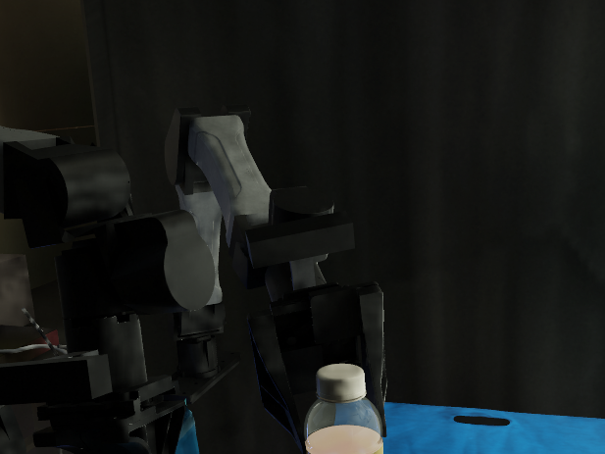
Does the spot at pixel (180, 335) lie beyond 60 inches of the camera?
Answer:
no
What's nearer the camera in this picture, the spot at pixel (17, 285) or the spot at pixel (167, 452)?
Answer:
The spot at pixel (167, 452) is closer to the camera.
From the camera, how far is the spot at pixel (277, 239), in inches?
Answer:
Looks like 24.3 inches.
